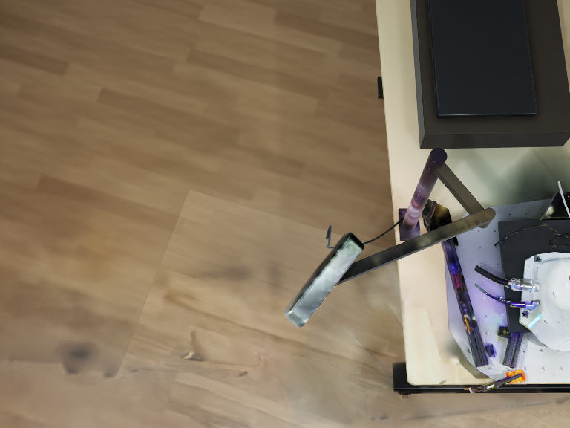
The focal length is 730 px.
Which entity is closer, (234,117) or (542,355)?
(542,355)

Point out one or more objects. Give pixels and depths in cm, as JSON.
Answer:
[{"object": "laptop", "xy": [487, 80], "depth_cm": 176.3}]

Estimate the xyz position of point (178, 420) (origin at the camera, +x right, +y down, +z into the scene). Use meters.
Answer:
(-0.343, 0.667, 2.360)

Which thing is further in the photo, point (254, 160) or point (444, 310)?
point (254, 160)

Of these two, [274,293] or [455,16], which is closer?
[455,16]

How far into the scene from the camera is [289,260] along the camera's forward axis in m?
2.509

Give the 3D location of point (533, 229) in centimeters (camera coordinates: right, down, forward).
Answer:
(58.0, 3.7, 171.0)

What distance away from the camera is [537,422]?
2.311m

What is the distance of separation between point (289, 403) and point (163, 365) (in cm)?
43.4

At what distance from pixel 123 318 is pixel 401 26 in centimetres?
131.5

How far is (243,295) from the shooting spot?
247.8 cm

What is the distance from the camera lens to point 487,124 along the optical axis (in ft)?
5.735

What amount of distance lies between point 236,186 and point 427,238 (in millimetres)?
1383

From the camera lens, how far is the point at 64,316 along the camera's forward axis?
2482 millimetres

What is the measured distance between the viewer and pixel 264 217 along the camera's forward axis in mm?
2561

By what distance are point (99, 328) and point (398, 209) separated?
1.204m

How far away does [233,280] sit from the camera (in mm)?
2496

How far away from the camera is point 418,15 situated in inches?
72.68
